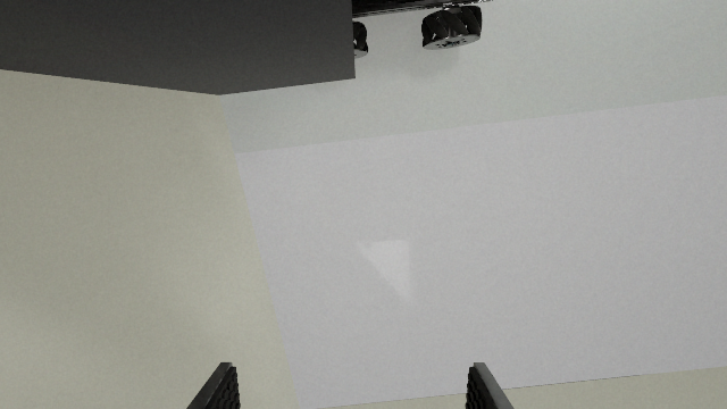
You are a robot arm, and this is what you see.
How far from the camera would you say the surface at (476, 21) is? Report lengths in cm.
81.4 cm

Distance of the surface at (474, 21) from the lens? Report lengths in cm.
80.9 cm

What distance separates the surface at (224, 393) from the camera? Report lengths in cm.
10.3 cm

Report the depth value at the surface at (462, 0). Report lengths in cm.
79.2 cm

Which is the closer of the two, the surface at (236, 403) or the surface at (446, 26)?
The surface at (236, 403)

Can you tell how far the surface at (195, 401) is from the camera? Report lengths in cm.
9.7 cm

